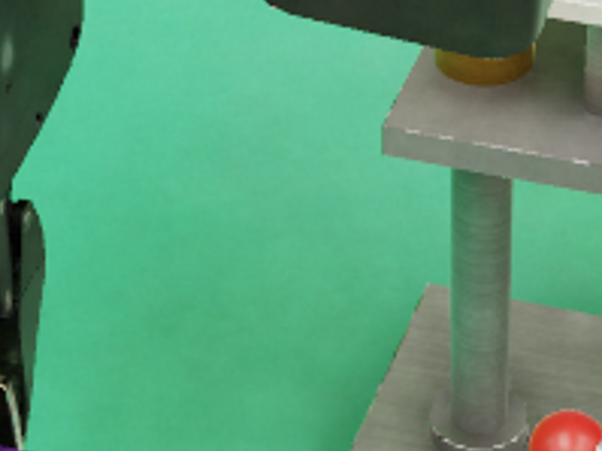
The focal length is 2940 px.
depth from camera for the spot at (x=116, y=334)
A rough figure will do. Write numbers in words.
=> Seventy-seven centimetres
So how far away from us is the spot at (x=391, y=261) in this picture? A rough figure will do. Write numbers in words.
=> Seventy-nine centimetres
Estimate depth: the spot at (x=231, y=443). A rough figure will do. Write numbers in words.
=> Seventy-four centimetres
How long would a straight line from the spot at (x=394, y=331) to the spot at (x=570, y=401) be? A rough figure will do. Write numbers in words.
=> Seven centimetres
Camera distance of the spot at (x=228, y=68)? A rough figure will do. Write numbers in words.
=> Eighty-six centimetres
